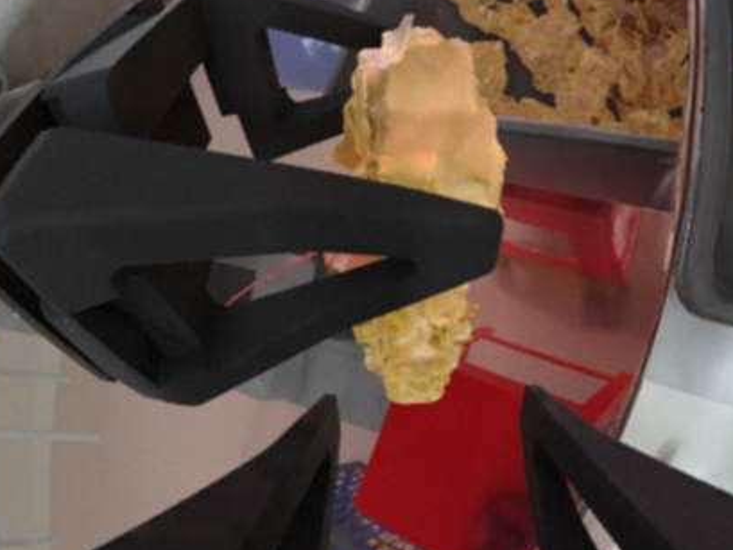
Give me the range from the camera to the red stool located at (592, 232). roughly 63.2 cm
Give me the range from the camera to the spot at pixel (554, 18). roughly 50.3 cm
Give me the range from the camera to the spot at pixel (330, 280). roughly 8.3 cm
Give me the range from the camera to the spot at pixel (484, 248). roughly 7.0 cm
